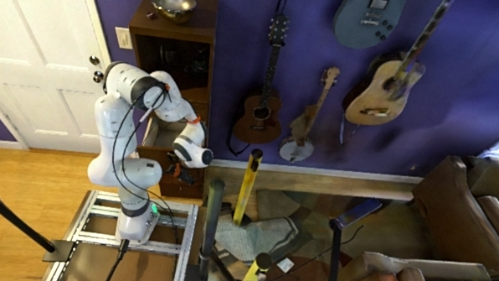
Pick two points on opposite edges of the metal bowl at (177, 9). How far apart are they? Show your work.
Physical size ≈ 17.0 cm
Edges: (155, 7), (195, 7)
Size in pixels = 195 − 155 = 40 px
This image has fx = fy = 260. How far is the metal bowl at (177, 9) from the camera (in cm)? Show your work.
Depth = focal length × physical size ÷ size in pixels = 260 × 17.0 ÷ 40 = 110.5 cm
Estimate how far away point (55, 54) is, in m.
1.66
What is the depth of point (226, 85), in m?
1.82
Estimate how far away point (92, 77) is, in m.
1.78
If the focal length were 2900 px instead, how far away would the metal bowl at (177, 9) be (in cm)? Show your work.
Depth = focal length × physical size ÷ size in pixels = 2900 × 17.0 ÷ 40 = 1232.5 cm
